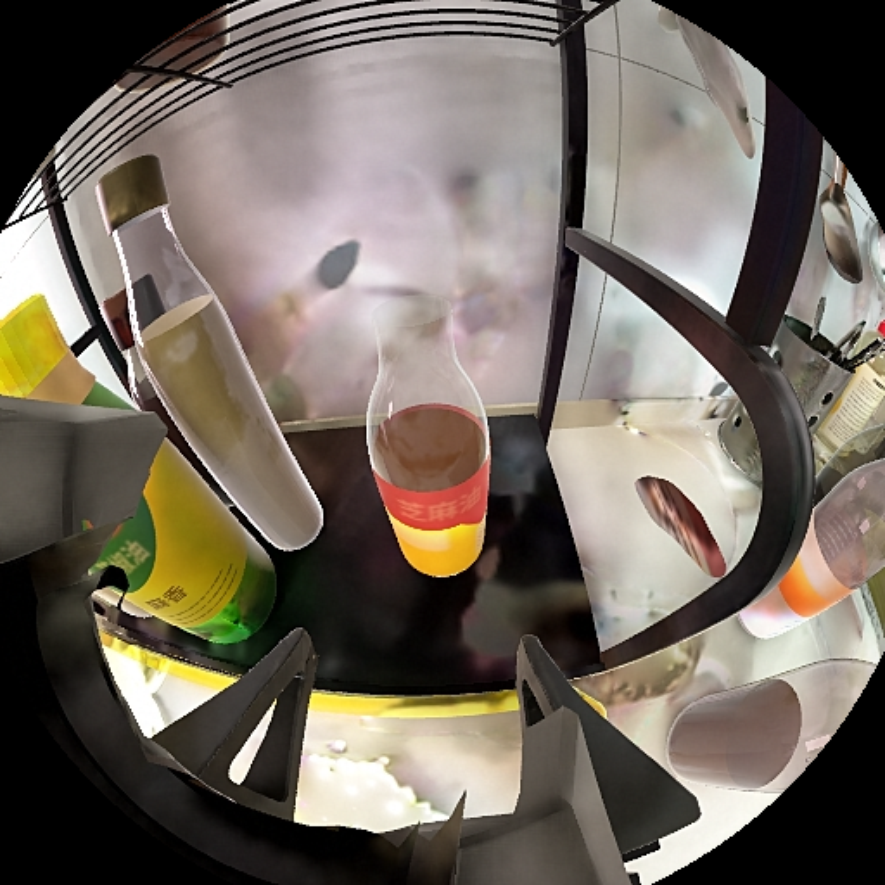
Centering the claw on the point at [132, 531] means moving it 111 millimetres to the left and 33 millimetres up.
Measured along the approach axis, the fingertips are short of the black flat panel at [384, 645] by 48 millimetres.
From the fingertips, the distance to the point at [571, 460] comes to 246 millimetres.
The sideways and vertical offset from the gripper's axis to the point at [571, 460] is 130 millimetres to the right and 31 millimetres down.
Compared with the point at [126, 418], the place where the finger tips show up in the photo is lower.
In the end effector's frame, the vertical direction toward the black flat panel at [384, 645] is down.
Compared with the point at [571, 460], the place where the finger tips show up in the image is lower.
